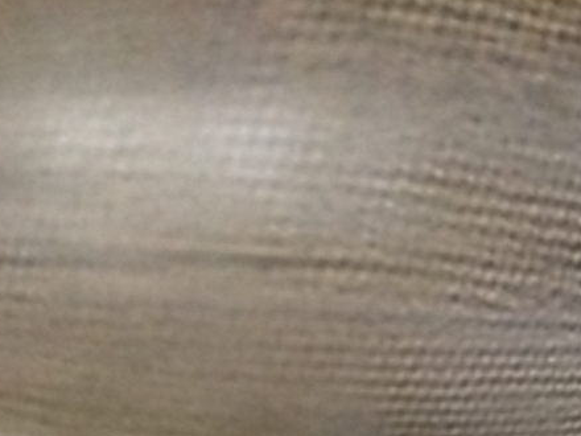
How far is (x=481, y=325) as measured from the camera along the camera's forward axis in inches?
4.96

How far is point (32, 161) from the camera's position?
0.126 meters

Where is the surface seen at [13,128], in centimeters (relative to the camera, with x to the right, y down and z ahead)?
(-7.2, -2.4, 12.5)

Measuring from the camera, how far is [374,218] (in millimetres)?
124

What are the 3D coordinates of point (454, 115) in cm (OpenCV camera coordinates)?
(3.8, -2.4, 11.9)

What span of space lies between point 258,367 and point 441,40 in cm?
9.2

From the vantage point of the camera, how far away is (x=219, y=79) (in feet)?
0.397

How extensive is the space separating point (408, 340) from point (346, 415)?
0.026 m

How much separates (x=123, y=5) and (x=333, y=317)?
0.303 feet

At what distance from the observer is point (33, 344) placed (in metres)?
0.133

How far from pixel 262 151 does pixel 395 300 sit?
0.157ft

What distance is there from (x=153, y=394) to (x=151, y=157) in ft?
0.202

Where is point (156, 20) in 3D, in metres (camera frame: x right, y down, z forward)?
(-0.032, -0.048, 0.119)

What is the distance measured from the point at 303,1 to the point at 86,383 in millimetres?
113

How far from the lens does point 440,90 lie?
0.389ft

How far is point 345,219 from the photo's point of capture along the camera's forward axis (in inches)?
4.88

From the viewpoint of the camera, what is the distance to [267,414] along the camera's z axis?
132 millimetres

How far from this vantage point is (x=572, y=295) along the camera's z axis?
12.4cm
